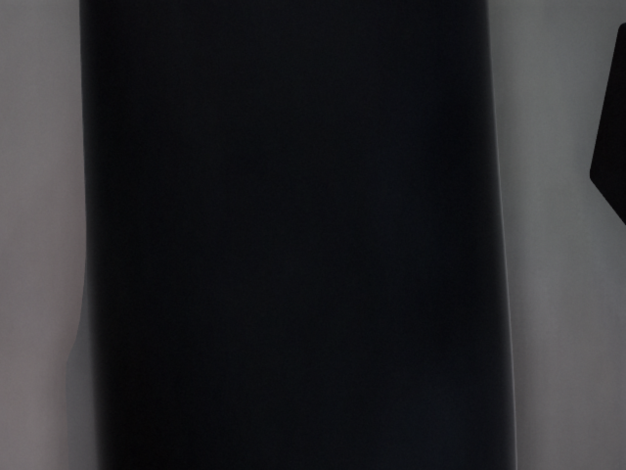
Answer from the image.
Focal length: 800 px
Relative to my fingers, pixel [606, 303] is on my right.
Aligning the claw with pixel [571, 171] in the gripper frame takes 5.5cm to the right and 2.8cm down.
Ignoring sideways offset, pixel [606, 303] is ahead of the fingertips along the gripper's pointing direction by 1.6cm.
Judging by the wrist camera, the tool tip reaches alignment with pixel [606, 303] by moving down.
